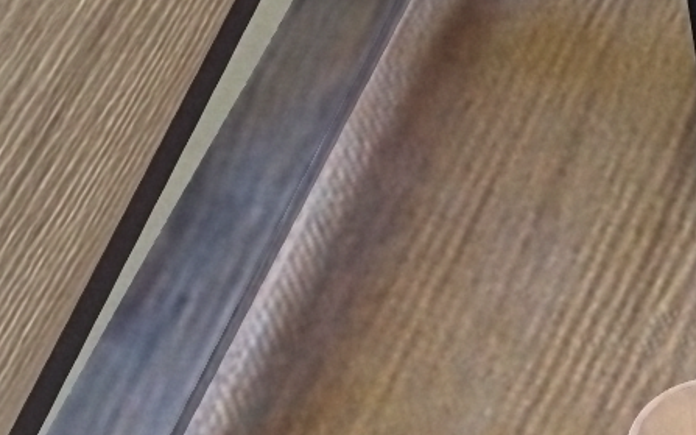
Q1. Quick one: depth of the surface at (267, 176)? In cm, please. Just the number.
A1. 87.6

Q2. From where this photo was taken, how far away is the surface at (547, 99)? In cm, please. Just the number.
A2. 89.8

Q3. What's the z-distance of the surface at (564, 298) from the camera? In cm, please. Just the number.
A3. 84.1

